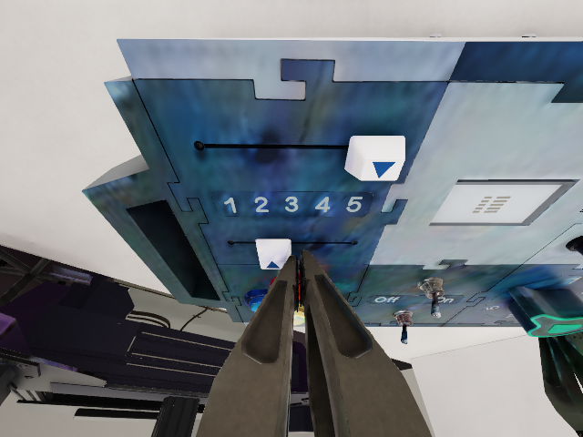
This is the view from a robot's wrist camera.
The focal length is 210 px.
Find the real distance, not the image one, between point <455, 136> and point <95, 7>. Straight line: 0.191 meters.
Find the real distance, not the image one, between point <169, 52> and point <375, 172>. Straight line: 0.074 meters.
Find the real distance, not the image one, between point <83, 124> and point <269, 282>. Straight line: 0.182 meters.
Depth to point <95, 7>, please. It's 0.112 meters away.
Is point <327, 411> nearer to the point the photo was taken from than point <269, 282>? Yes
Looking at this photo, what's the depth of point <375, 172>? Approximately 0.071 meters.
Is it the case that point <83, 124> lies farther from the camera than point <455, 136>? Yes
